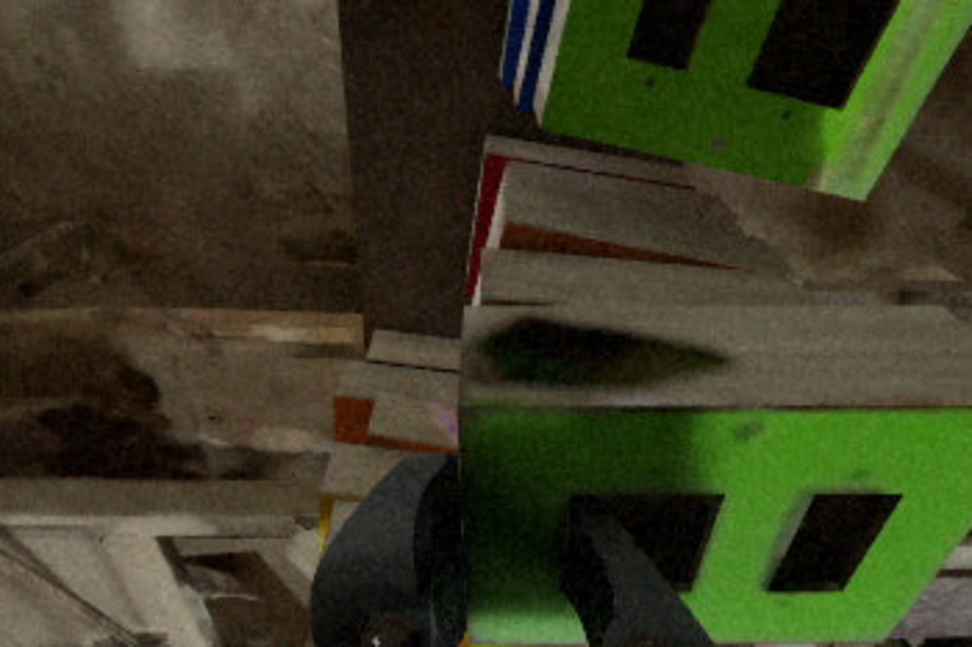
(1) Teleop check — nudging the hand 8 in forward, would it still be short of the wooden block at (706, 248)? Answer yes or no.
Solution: no
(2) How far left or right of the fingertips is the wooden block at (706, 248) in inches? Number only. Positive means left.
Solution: -3.0
